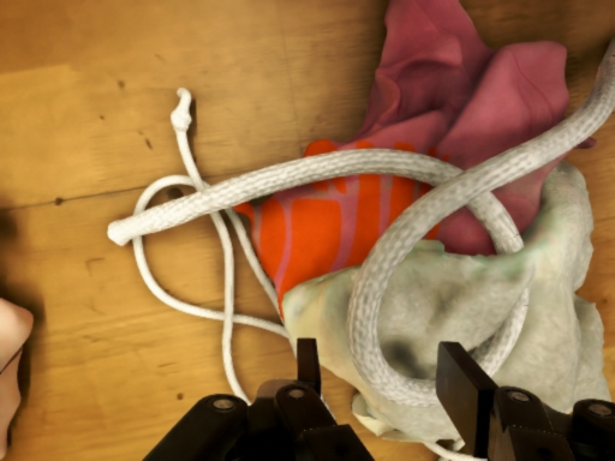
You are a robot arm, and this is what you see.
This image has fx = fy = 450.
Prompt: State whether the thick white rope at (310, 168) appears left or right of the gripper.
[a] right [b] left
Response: b

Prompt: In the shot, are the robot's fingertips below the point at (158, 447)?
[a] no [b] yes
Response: a

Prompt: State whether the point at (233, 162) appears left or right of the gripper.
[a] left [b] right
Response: a

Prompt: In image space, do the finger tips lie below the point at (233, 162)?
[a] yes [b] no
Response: a

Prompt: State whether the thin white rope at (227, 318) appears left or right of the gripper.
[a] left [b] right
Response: a

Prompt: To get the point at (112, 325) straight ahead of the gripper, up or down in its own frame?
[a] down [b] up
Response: a

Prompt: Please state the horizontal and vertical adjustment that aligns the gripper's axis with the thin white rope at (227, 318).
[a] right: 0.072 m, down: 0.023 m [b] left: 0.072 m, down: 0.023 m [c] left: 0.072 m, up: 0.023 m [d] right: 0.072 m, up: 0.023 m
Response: b

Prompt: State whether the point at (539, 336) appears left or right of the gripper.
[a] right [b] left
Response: a

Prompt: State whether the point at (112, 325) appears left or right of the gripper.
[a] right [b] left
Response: b

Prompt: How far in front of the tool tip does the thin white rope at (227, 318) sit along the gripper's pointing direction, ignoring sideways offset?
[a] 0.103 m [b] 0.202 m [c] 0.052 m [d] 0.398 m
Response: a

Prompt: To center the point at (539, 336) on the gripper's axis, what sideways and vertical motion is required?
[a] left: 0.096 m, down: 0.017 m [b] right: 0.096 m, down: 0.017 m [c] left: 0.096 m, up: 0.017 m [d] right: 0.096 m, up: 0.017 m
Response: b

